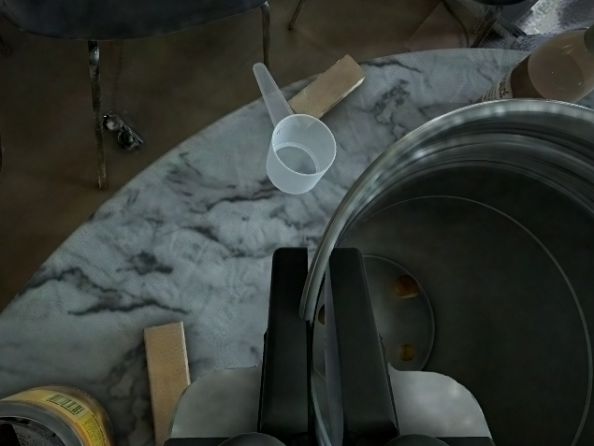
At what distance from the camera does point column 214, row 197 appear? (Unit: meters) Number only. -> 0.314
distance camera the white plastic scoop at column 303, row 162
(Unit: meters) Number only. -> 0.334
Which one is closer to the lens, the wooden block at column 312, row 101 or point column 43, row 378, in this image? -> point column 43, row 378
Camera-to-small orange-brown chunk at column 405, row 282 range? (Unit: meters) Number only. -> 0.185
